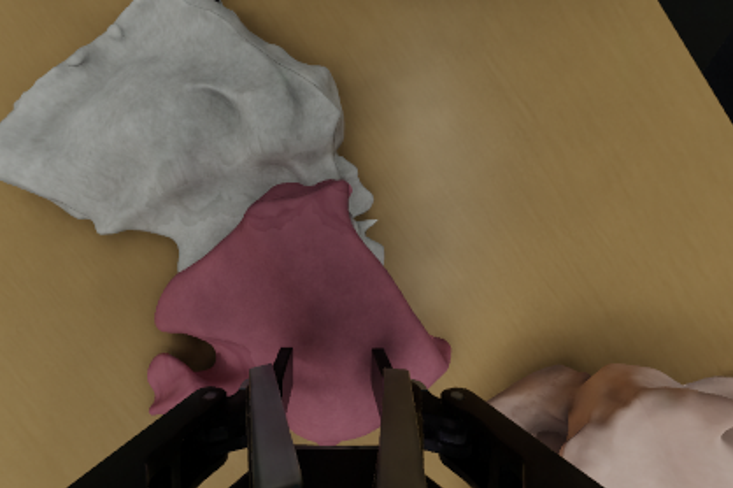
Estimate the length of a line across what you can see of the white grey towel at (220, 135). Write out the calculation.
Physical size ≈ 14.3 cm
Edges: (167, 236), (270, 44)
Size in pixels = √((270 - 167)² + (236 - 44)²) = 218 px
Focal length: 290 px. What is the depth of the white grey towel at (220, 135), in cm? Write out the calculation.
Depth = focal length · physical size / size in pixels = 290 · 14.3 / 218 = 19.0 cm
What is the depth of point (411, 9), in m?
0.209
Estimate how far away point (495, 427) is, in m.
0.093
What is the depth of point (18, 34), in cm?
20.8
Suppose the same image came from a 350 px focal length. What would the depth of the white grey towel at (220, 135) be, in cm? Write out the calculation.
Depth = focal length · physical size / size in pixels = 350 · 14.3 / 218 = 23.0 cm
